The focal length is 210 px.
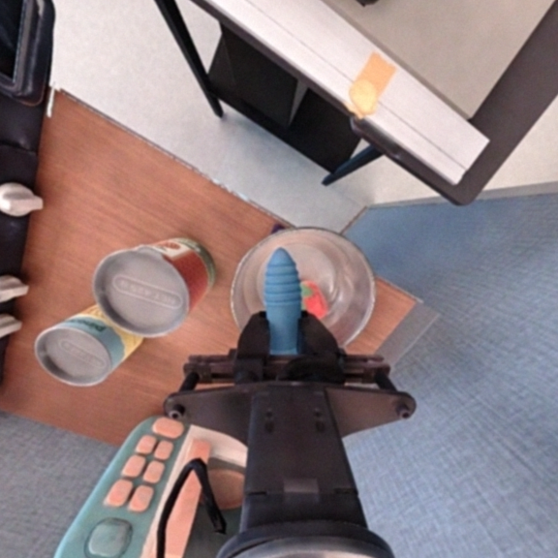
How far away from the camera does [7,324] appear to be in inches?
8.11

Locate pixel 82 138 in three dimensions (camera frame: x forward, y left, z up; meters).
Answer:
(0.185, 0.172, 0.121)

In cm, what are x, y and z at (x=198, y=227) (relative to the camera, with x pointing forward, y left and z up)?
(20.9, 8.2, 5.0)

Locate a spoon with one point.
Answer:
(282, 341)

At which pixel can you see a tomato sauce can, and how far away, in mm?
(165, 276), 146 mm

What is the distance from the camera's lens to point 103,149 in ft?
0.615

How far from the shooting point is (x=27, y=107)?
166 millimetres

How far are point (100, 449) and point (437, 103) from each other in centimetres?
57.1

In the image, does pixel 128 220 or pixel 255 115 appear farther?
pixel 255 115

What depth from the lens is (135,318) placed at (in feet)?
0.503

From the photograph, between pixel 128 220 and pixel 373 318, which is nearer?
pixel 128 220

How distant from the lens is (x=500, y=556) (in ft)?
0.484

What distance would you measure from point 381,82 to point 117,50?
1.027 metres

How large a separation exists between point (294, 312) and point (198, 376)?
62 millimetres

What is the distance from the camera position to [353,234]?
0.836 metres

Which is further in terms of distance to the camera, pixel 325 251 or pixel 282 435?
pixel 325 251

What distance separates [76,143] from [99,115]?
0.033 meters

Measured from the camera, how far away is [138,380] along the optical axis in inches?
10.05

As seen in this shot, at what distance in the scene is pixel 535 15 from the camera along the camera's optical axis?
177 millimetres
